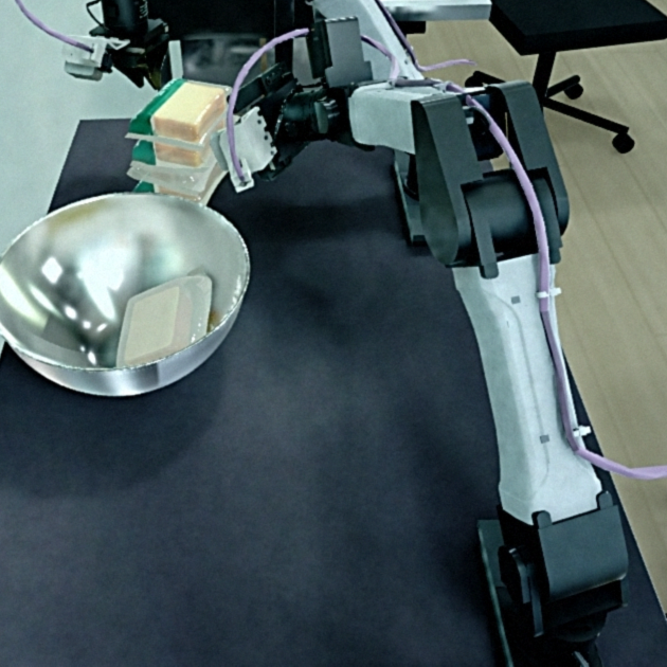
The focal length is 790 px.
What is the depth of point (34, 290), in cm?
92.2
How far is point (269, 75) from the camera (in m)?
0.94
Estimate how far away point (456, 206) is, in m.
0.56
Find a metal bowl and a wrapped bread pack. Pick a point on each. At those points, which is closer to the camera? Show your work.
Metal bowl: at (75, 326), depth: about 94.5 cm
Wrapped bread pack: at (194, 111), depth: about 108.0 cm
Compare the depths: 94.5 < 108.0
Closer: metal bowl
